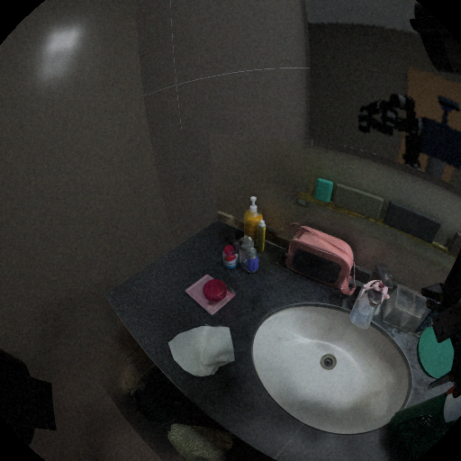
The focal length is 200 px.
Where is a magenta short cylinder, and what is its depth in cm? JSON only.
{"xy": [209, 289], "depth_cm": 59.5}
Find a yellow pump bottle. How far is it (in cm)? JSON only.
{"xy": [253, 212], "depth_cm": 72.0}
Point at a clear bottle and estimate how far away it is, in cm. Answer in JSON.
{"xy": [247, 244], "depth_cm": 65.9}
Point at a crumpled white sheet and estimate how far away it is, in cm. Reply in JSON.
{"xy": [201, 344], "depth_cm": 47.6}
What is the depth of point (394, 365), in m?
0.39
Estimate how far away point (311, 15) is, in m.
0.28
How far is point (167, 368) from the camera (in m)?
0.42
